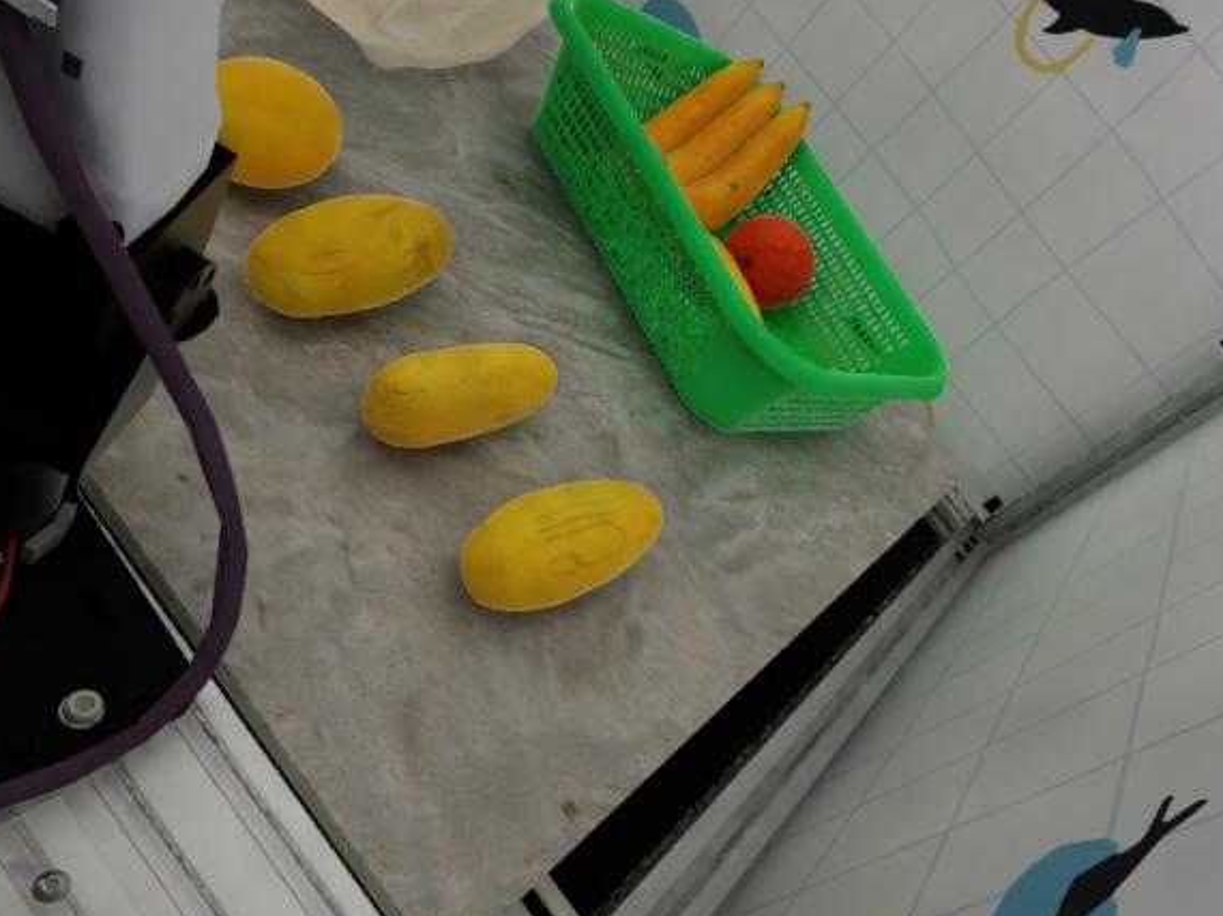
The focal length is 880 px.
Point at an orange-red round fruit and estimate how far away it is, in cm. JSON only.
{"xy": [762, 241], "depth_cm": 71.7}
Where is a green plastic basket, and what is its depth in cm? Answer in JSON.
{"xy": [754, 367], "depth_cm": 56.7}
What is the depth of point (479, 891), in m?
0.347
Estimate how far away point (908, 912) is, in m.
0.330
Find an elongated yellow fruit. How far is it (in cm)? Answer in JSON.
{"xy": [367, 252], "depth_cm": 43.5}
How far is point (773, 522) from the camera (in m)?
0.620
